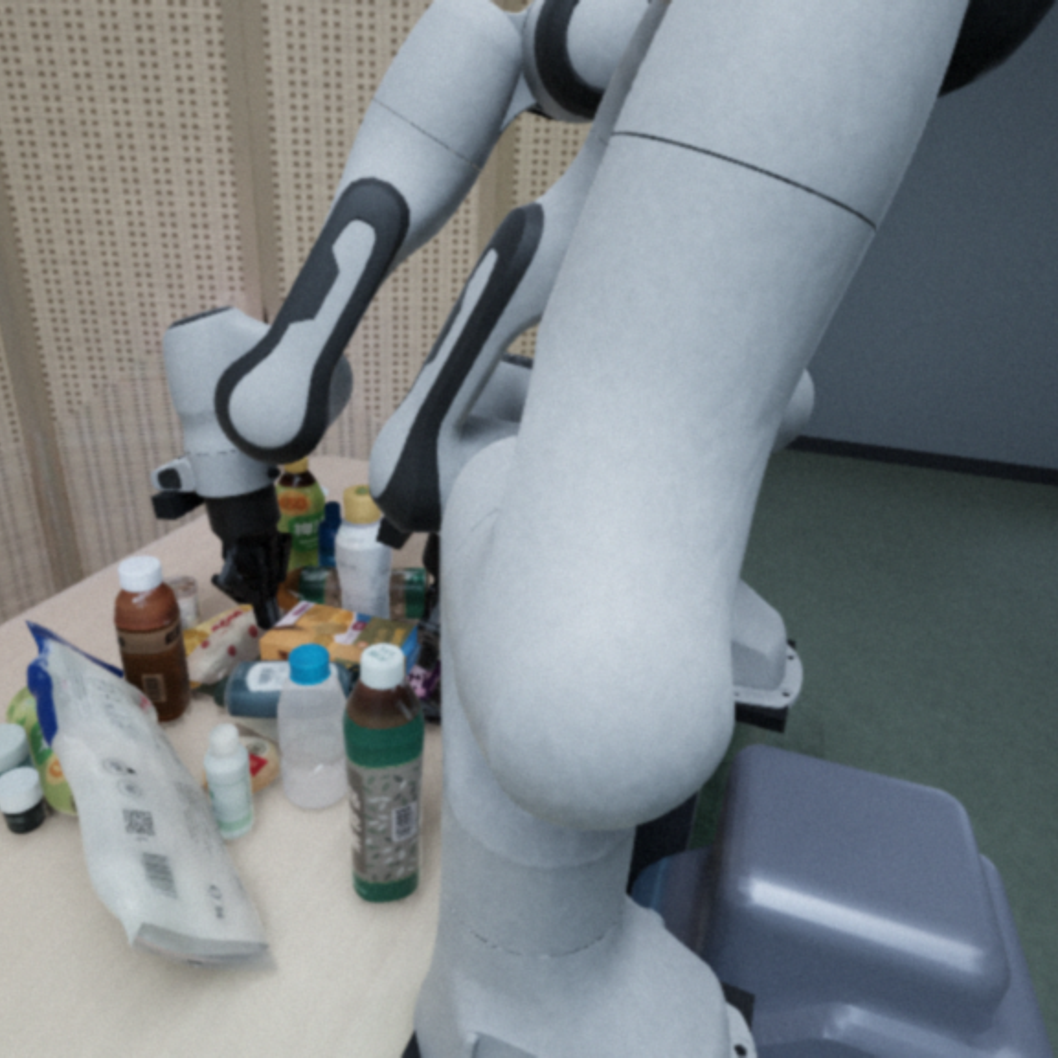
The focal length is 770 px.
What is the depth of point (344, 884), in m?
0.63
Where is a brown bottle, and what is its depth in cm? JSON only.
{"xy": [164, 673], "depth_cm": 77.0}
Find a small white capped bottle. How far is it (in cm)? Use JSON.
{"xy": [234, 807], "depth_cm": 64.9}
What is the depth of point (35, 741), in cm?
69.1
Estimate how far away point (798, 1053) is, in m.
0.61
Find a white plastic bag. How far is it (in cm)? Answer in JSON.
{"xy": [129, 831], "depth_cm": 54.1}
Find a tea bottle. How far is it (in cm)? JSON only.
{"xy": [373, 772], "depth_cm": 54.7}
